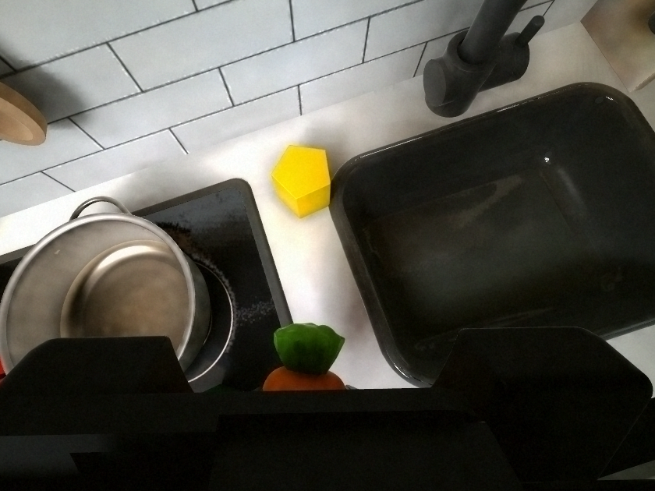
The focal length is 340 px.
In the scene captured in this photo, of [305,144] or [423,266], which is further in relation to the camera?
[423,266]

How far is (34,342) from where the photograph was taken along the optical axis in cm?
20.2

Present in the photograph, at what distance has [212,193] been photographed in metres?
0.264

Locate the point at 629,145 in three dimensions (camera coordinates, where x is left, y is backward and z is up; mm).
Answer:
(-224, -285, 75)

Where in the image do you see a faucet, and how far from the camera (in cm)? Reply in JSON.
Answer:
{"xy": [444, 72], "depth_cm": 24.7}

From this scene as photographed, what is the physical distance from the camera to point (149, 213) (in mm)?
259

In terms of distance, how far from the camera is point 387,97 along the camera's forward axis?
29.1cm

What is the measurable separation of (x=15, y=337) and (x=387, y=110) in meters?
0.305

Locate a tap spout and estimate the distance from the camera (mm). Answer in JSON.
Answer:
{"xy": [475, 49], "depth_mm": 231}

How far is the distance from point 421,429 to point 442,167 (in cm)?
30.3

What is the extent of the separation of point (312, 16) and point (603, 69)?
0.243m

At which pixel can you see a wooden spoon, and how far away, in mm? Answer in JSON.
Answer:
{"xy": [17, 118], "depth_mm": 159}

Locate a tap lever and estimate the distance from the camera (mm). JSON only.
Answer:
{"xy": [523, 47], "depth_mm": 253}

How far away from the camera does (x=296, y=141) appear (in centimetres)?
28.0

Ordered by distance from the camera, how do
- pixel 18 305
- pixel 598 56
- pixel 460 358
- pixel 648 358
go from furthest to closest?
pixel 598 56 > pixel 648 358 > pixel 18 305 > pixel 460 358

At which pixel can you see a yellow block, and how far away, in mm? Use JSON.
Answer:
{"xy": [302, 180], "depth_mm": 228}

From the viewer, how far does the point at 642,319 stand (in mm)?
243

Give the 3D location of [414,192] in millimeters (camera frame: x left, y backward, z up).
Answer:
(-77, -328, 48)

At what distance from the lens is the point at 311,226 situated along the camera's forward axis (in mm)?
261

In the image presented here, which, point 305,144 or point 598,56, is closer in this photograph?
point 305,144

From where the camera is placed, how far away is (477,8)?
250mm

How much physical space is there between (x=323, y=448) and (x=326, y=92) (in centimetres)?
27.4
